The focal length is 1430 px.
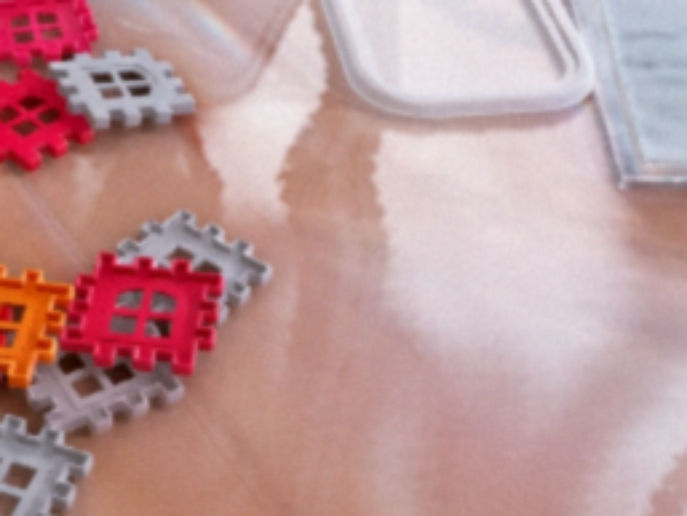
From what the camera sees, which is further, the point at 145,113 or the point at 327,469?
the point at 145,113

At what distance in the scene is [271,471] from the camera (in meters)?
0.478

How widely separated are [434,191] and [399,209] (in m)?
0.020

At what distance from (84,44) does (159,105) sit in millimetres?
68

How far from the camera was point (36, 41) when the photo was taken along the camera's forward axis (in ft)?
2.124

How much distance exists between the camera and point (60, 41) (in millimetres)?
649

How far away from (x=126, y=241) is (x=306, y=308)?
74 millimetres

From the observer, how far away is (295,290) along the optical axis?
54.5 cm

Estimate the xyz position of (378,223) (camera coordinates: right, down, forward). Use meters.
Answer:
(0.014, -0.014, 0.578)

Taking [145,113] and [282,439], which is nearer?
[282,439]

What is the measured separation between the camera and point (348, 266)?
55.8 centimetres

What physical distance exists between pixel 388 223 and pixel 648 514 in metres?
0.161

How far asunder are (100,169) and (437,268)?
0.145 metres

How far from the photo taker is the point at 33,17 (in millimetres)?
662

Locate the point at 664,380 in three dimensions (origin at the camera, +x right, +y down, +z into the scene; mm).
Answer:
(115, 44, 527)

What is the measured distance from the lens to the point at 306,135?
61.7 cm

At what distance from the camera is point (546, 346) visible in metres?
0.535

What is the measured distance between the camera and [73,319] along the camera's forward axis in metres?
0.509

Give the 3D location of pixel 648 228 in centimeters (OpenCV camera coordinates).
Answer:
(12.2, -1.2, 59.1)

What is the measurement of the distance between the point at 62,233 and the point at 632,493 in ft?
0.770
